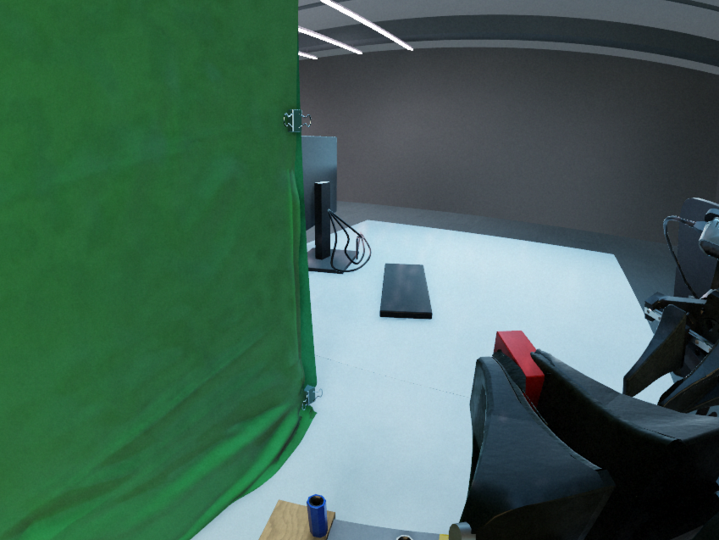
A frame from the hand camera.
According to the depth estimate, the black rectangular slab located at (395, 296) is 1.130 m from the camera.
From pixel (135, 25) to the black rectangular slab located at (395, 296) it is 0.960 m.
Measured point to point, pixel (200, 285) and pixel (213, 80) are 0.228 m apart.
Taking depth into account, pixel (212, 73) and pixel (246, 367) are 0.375 m apart.
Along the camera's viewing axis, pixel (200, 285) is 0.419 m out.
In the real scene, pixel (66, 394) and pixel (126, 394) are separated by 0.069 m, point to point.
